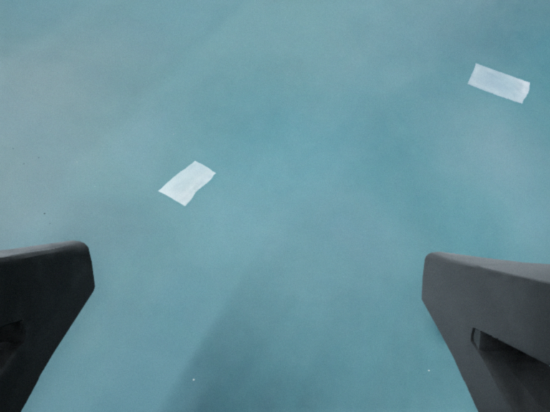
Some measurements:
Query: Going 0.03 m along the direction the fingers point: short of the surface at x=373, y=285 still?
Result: Yep.
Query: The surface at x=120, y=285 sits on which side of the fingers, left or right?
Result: left
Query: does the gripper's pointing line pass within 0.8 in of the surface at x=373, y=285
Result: Nope.
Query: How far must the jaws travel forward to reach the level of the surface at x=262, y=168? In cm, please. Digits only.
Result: 8.6
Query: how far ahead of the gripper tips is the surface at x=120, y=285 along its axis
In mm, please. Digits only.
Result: 39
